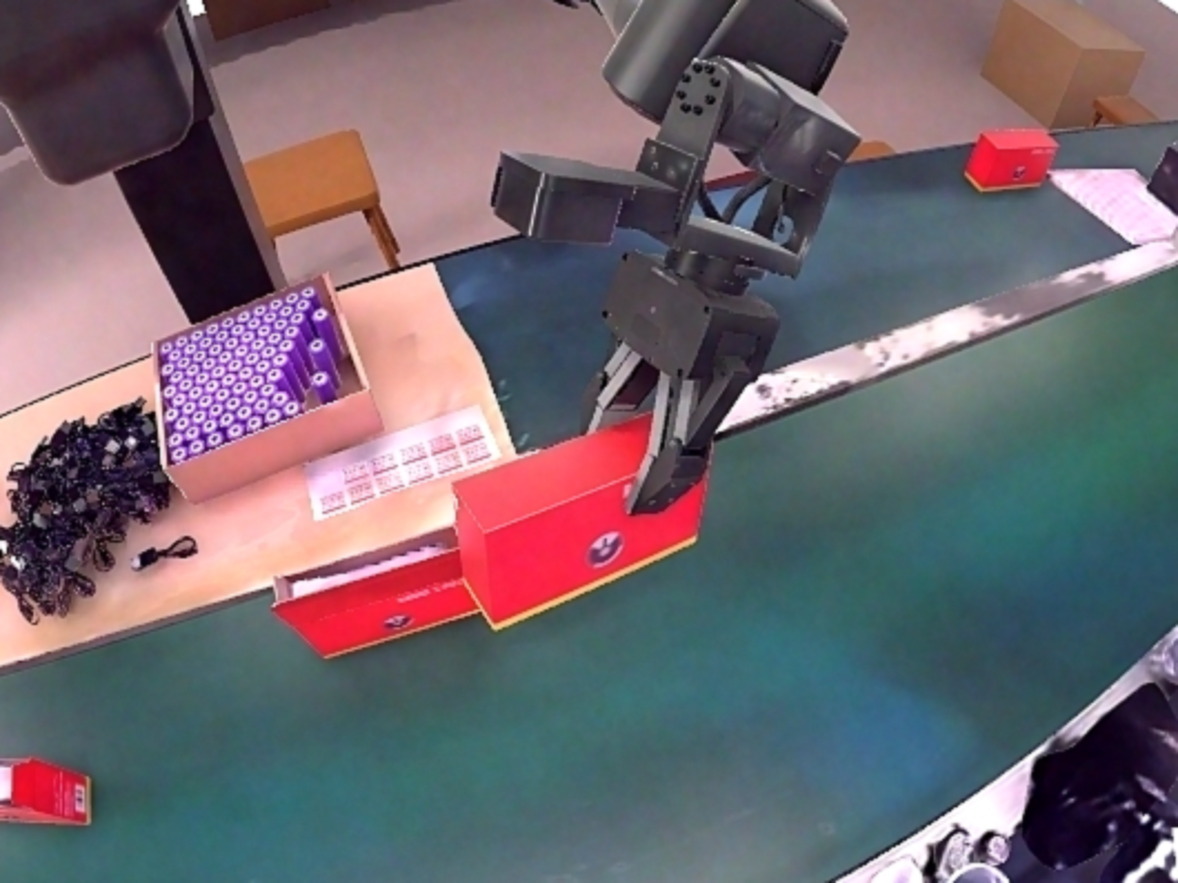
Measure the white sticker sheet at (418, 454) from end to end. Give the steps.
Real size ≈ 18.4 cm
Edges: (309, 493), (488, 430)
Size in the image = √((488 − 309)² + (493 − 430)²) = 190 px
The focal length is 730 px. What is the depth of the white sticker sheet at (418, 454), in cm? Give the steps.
Distance = focal length × real size ÷ size in the image = 730 × 18.4 ÷ 190 = 70.7 cm
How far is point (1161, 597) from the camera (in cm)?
56.6
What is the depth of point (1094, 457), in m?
0.665
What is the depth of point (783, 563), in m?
0.621
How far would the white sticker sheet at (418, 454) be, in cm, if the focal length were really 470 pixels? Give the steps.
Distance = focal length × real size ÷ size in the image = 470 × 18.4 ÷ 190 = 45.5 cm
